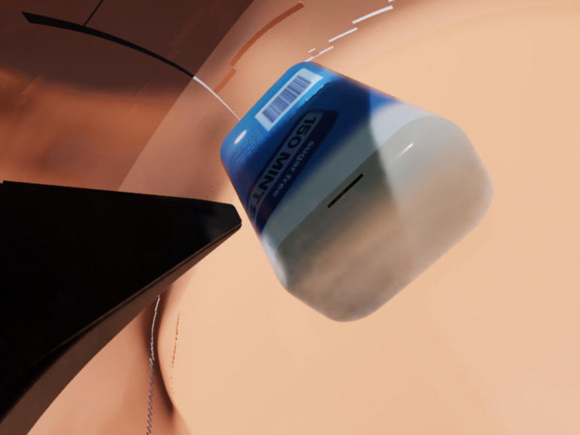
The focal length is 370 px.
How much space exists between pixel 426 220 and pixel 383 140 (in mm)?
22

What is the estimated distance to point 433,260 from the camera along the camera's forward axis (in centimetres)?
10.1

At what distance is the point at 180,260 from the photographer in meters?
0.094

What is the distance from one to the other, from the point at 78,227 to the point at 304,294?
61 mm

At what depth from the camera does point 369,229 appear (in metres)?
0.087

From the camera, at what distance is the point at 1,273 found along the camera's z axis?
7.1 cm

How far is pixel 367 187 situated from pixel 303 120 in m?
0.043

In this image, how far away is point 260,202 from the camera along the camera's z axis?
0.110 meters

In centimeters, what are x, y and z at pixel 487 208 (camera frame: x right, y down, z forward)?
(5.0, -0.2, 9.8)

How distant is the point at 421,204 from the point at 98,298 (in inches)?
2.94

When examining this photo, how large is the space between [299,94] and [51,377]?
10.9 cm

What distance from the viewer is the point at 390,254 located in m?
0.093

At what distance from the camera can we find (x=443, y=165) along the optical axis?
0.277 feet

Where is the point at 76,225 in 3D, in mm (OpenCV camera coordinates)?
(-56, 2, 91)

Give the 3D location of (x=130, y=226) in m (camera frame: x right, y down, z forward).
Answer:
(-0.044, 0.003, 0.099)

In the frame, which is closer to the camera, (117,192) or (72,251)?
(72,251)

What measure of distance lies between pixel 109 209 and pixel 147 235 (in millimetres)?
15

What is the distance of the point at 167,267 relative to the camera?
90 mm

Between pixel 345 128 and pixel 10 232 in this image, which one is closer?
pixel 10 232

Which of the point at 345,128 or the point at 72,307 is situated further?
the point at 345,128

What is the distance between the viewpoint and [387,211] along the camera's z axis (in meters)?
0.086
